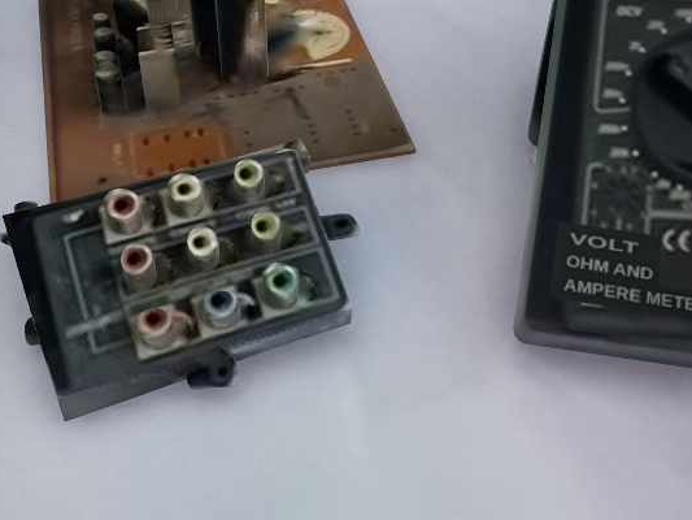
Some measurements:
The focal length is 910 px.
Out of the spot at 397,155 and the black rca jack block located at 155,284, which one is the farther away?

the spot at 397,155

From where this photo was taken, how far away is the spot at 664,21 (cm)? A rough figure will do.

about 23 cm

Can you tell if the spot at 557,126 is closer to the camera than the spot at 88,92? Write 1 for yes and 0 for no.

1

How far apart are the spot at 88,92 and the black rca jack block located at 155,284 in real space, point to point (cm)? A rough figure will do.

about 12 cm

What's the depth to the spot at 87,312 (cm)? A rough figure will do.

about 22 cm

Guess how far the spot at 214,235 is from the lens. Measure in cm. A rough figure will do.

about 22 cm

Work out how far the spot at 87,312 is from the spot at 557,126. Measure in cm. A rough figure will do.

about 13 cm

